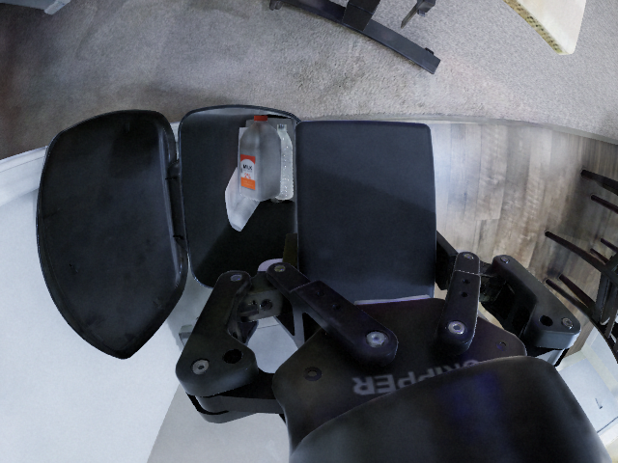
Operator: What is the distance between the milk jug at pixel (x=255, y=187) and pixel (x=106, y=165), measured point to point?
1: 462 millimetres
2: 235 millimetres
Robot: 1
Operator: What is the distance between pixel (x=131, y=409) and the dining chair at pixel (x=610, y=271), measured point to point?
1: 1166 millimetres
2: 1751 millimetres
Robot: 2
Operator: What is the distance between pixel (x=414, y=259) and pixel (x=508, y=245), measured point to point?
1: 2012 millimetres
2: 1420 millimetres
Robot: 2
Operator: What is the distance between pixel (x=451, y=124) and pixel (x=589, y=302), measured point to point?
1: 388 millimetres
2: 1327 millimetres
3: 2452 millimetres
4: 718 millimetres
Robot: 2
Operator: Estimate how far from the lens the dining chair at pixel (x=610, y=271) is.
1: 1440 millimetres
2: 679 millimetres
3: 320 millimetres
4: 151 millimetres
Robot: 2
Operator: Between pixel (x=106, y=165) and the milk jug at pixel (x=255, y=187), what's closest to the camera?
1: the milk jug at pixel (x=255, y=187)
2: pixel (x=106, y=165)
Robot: 2
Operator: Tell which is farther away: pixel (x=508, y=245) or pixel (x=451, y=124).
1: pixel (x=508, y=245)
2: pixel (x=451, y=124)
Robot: 1
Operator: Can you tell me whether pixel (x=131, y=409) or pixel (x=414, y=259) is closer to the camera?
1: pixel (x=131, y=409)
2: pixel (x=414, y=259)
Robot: 2
